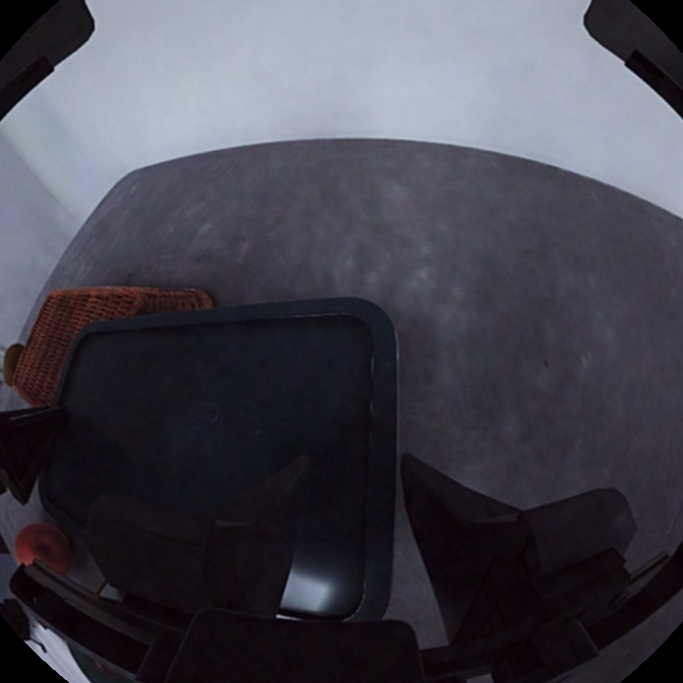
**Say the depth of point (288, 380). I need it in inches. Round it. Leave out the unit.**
6

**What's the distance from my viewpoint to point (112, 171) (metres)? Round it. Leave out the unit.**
0.52

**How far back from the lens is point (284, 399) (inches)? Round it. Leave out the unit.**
6

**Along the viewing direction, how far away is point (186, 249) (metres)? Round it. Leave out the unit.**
0.32

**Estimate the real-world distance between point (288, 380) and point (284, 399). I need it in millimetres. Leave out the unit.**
9

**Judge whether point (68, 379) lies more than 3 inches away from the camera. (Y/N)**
Y.

